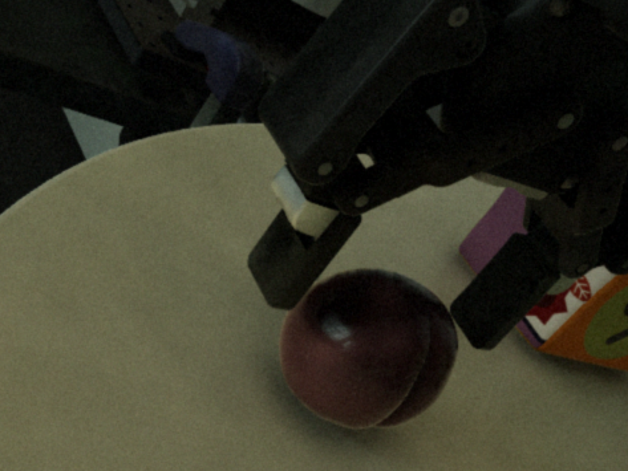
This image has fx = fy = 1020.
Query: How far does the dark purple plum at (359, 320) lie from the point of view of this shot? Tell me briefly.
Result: 302 millimetres or so.
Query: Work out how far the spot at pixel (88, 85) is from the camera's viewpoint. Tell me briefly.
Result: 594 millimetres or so.
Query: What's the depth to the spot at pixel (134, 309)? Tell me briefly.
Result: Approximately 313 millimetres.
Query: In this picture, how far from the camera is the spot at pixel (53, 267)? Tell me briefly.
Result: Somewhere near 306 millimetres.
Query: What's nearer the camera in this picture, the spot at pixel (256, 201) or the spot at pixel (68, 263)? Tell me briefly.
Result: Looks like the spot at pixel (68, 263).
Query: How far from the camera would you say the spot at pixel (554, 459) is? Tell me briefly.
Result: Depth: 399 millimetres.
